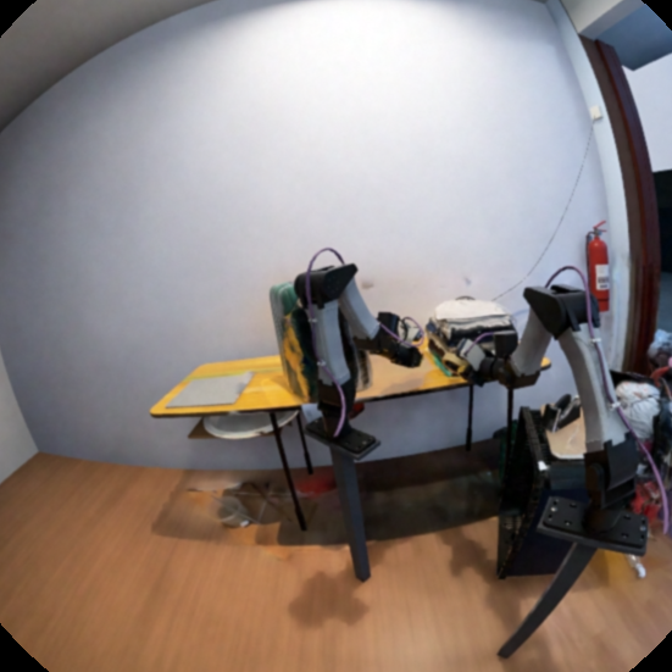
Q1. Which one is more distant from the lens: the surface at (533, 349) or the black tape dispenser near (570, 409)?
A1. black tape dispenser near (570, 409)

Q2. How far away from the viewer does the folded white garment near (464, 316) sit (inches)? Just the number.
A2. 37.6

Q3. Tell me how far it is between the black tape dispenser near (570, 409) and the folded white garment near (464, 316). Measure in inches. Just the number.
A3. 18.8

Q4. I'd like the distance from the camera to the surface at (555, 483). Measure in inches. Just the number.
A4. 24.2

